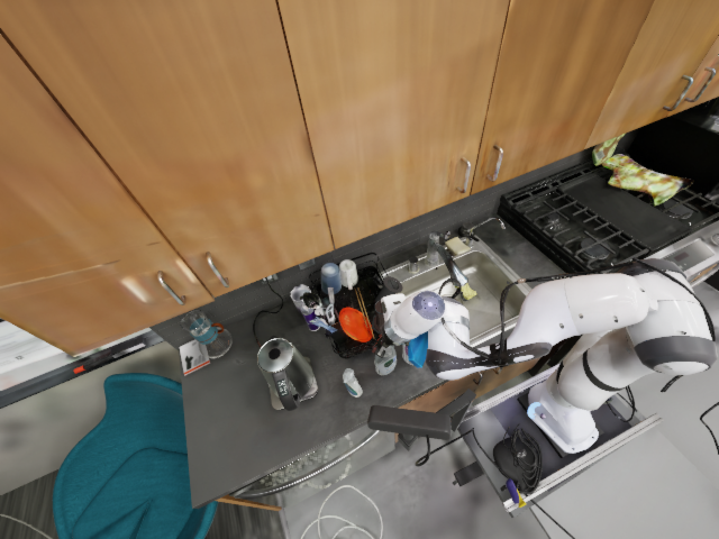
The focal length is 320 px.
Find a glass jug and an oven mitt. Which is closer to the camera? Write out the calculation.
Glass jug: at (210, 334), depth ≈ 120.1 cm
Oven mitt: at (626, 175), depth ≈ 153.9 cm
Comparison: 120.1 < 153.9
Closer to the camera: glass jug
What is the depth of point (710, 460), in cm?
161.2
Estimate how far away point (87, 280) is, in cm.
65.3
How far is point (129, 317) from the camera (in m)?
0.76
